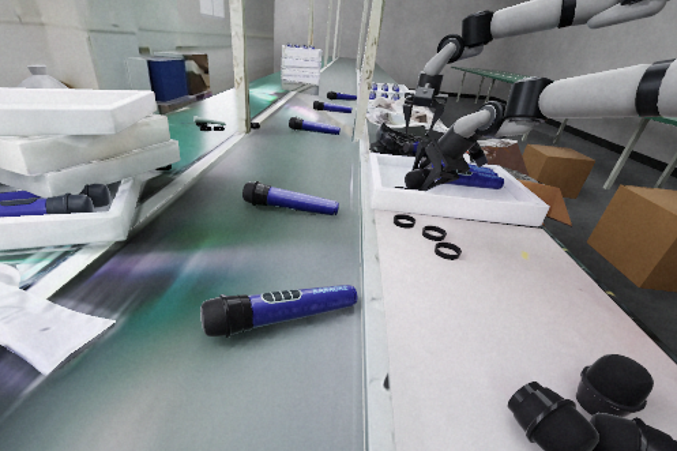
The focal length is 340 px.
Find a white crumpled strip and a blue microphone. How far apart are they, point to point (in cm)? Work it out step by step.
White crumpled strip: pixel (0, 304), depth ~ 41.1 cm
Blue microphone: pixel (245, 316), depth ~ 38.8 cm
Offset across the image ~ 30.0 cm
Depth offset = 41.1 - 38.8 = 2.3 cm
Straight-line distance = sqrt(offset across the image**2 + depth offset**2) = sqrt(30.0**2 + 2.3**2) = 30.1 cm
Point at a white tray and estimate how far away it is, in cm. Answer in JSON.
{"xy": [510, 202], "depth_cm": 68.7}
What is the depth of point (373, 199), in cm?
70.9
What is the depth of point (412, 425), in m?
0.315
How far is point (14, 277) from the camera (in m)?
0.455
